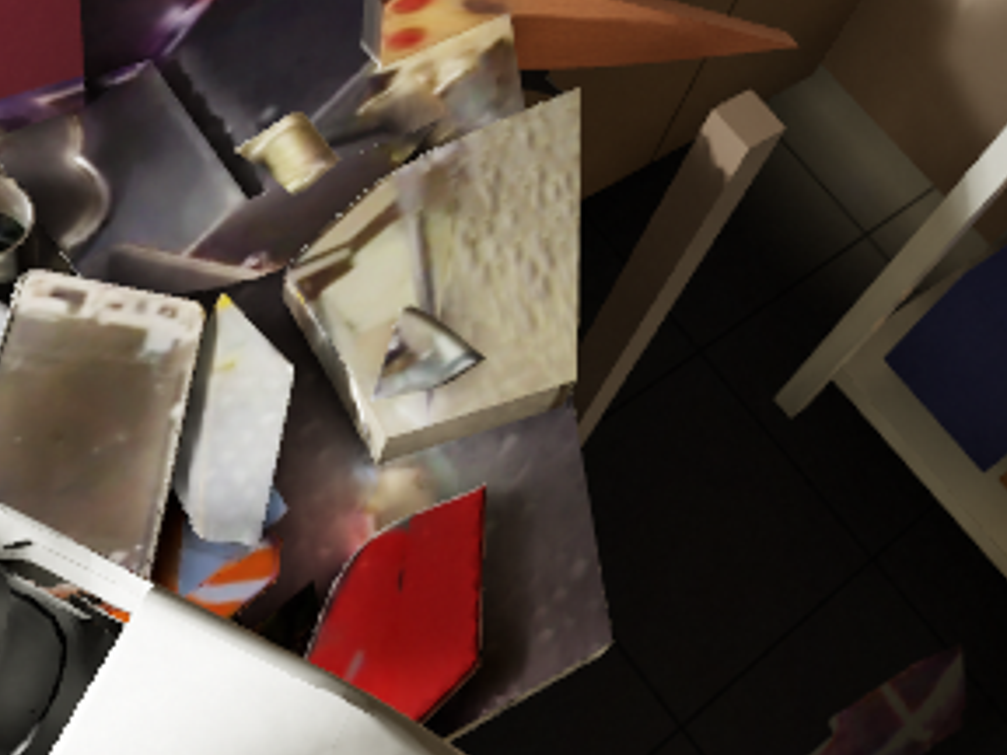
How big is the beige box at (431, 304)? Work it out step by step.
Physical span ≈ 15.6 cm
Edges: (315, 354), (580, 242)
Span in pixels = sqrt((580 - 315)^2 + (354 - 242)^2) = 288 px
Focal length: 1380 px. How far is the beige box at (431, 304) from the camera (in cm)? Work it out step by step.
Distance from the camera = focal length * physical span / span in pixels = 1380 * 15.6 / 288 = 74.8 cm
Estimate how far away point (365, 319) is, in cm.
69.0
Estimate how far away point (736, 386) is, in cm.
159.4
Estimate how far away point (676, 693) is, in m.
1.405
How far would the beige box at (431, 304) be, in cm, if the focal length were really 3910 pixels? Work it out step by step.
Distance from the camera = focal length * physical span / span in pixels = 3910 * 15.6 / 288 = 211.8 cm
